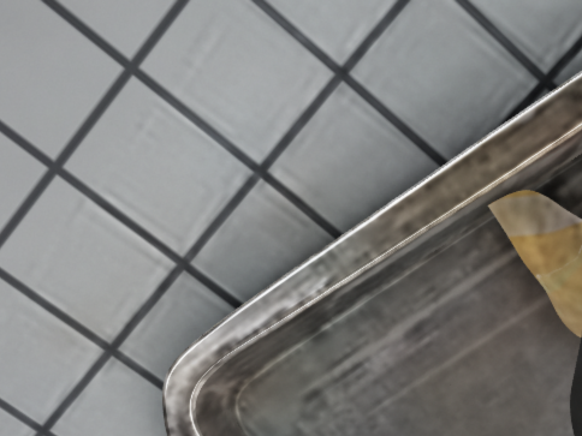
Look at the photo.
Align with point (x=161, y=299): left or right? Left.
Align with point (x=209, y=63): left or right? Left.
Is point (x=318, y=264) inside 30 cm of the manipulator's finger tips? Yes.
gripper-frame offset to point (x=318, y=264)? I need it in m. 0.006 m to the right, 0.043 m down, 0.094 m forward.
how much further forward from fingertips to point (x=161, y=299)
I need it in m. About 0.106 m.
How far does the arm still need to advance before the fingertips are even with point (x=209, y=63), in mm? About 121 mm.
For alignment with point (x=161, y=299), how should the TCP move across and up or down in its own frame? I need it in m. 0.045 m to the left, 0.062 m down.
